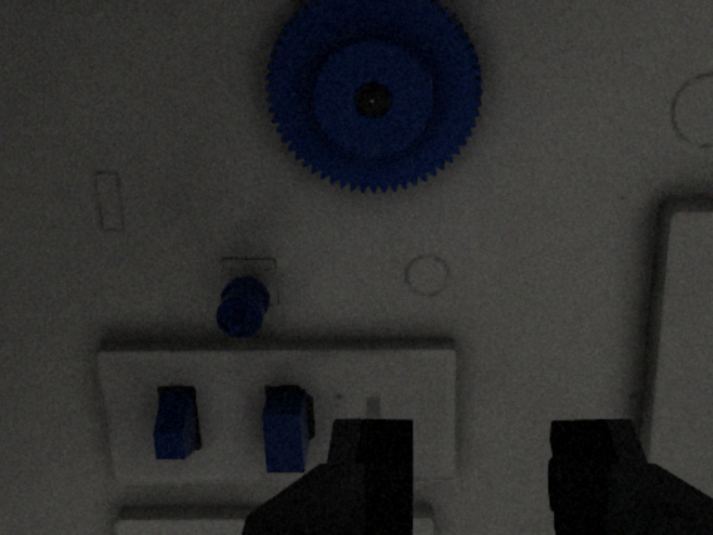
I'm the arm. In my wrist camera, how far is the big blue gear above or below where I'm pointing? (in cm)

5.2 up

Is the blue stepped cylinder at a distance of less than 8 cm from the tips of the gripper fingers? True or false?

false

My fingers need to get to the point at (118, 207). Left or right, up or down, forward or back, by how much each? (in cm)

10.6 left, 0.0 up and 13.7 forward

Robot, how far are your fingertips from the small blue block at (176, 422)? (in cm)

16.0

How far do the arm's fingertips sit from the point at (115, 37)? (in cm)

17.9

The big blue gear: left or right of the hand?

left

If the end effector travels 30 cm straight along where it's pointed, does it stop short of the big blue gear? True or false?

false

